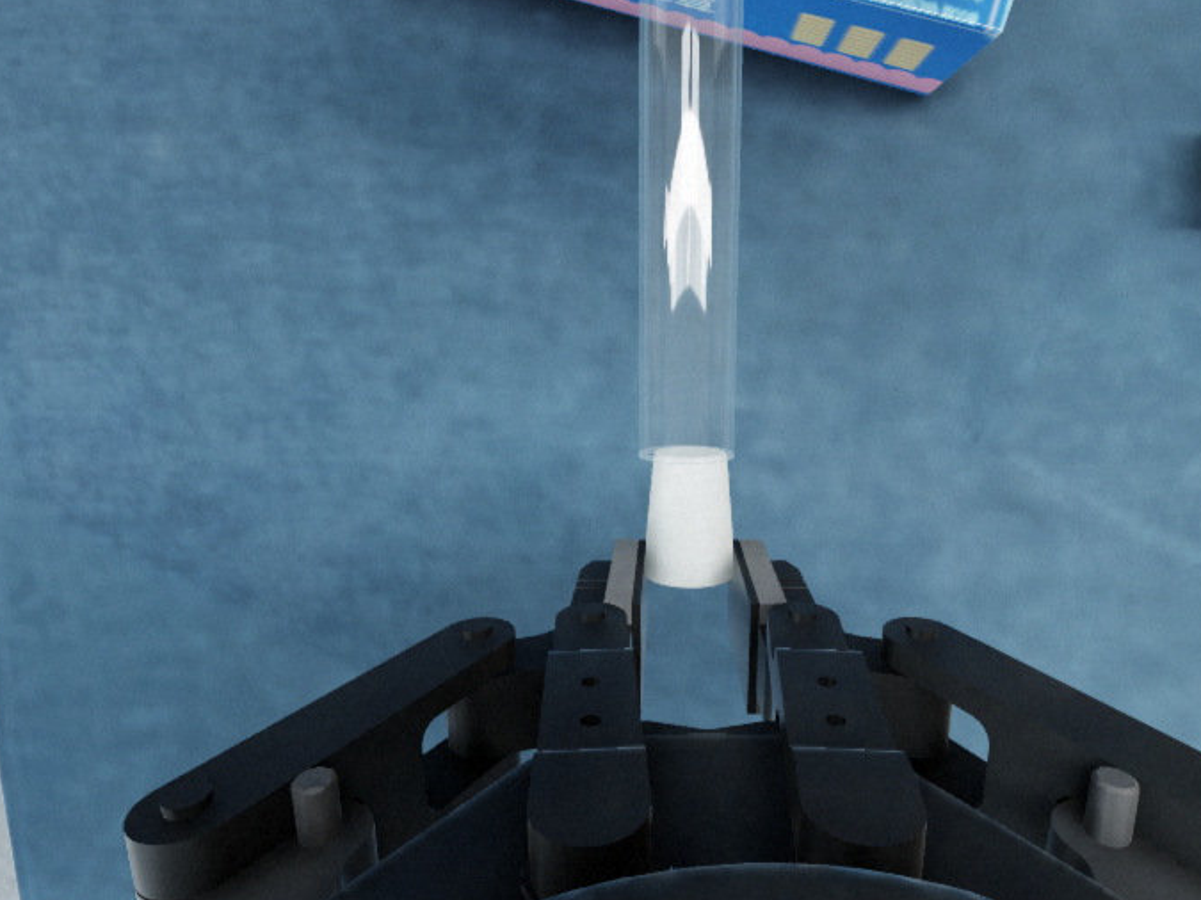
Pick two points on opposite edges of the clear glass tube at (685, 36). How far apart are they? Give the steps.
True size ~ 1.9 cm
Endpoints: (640, 36), (741, 36)
Size in the image = 741 - 640 = 101 px
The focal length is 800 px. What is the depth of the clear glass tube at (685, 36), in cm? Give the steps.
Depth = focal length * true size / size in the image = 800 * 1.9 / 101 = 15.0 cm
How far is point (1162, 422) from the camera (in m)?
0.29
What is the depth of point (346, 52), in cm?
26.8
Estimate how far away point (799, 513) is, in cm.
29.4
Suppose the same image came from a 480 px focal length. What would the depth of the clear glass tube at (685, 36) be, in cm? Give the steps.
Depth = focal length * true size / size in the image = 480 * 1.9 / 101 = 9.0 cm
